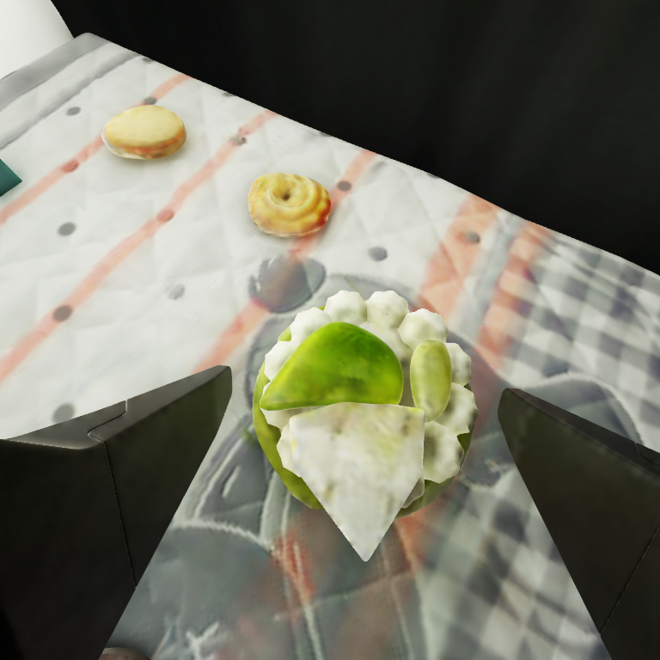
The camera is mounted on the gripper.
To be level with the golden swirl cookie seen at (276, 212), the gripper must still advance 7.4 cm.
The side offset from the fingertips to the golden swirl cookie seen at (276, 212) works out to 4.1 cm to the left.
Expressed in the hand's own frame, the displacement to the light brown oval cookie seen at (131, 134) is 12.4 cm to the left, 9.2 cm up and 10.4 cm forward.
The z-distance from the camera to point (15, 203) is 17.3 cm.
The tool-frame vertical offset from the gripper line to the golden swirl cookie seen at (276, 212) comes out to 5.3 cm up.
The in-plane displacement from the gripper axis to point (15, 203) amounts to 17.7 cm to the left and 5.8 cm up.
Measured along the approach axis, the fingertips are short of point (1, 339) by 2.8 cm.
